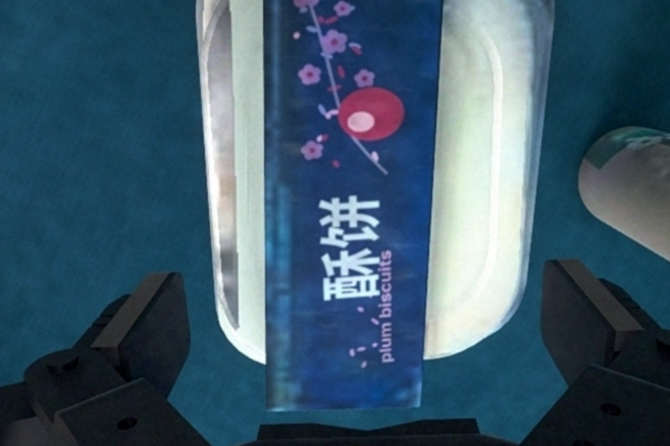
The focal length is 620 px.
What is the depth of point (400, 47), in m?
0.20
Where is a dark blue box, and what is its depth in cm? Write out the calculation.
Position in the image: (368, 313)
Edge pixels: (264, 161), (434, 161)
Size in pixels = 434 - 264 = 170 px
Physical size: about 5.8 cm
Distance = focal length * physical size / size in pixels = 620 * 5.8 / 170 = 21.2 cm
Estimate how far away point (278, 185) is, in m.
0.21
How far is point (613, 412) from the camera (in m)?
0.08
